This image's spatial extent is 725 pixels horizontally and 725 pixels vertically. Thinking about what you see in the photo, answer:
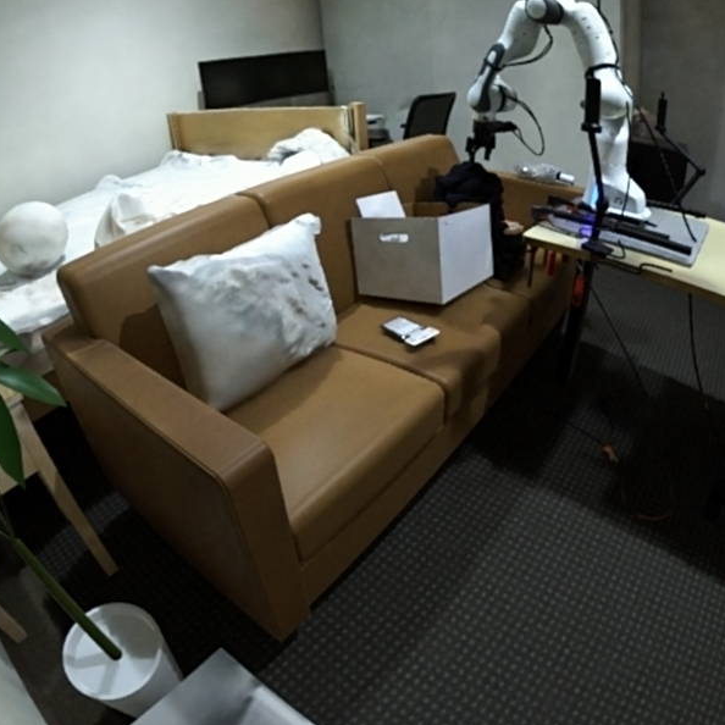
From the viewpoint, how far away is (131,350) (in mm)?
1085

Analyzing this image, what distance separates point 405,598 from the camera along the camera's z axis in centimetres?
122.3

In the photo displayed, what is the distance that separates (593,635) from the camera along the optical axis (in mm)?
1077

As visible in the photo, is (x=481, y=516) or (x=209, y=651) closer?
(x=209, y=651)

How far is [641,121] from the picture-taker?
8.719 ft

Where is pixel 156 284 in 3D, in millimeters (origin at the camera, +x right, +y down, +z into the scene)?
(-431, -167, 982)

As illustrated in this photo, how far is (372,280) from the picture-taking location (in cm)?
159.1

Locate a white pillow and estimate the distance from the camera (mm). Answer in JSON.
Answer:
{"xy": [243, 336], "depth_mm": 1100}

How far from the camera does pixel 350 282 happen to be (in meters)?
1.634

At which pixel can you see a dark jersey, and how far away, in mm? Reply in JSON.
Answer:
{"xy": [457, 191], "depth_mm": 1735}

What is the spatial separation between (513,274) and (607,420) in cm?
66.8

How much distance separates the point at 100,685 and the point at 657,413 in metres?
2.054

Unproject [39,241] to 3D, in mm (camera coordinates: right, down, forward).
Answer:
(-1119, -438, 1454)

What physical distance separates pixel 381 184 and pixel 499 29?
6.627 ft

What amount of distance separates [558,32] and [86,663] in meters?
3.674

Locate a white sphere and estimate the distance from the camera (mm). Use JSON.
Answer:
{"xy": [45, 227], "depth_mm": 1467}

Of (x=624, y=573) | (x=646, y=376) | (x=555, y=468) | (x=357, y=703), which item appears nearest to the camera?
(x=357, y=703)

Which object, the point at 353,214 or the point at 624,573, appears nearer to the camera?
the point at 624,573

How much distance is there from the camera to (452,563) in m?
1.310

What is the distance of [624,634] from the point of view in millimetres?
1065

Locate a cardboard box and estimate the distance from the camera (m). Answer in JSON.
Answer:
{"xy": [424, 261], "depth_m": 1.451}
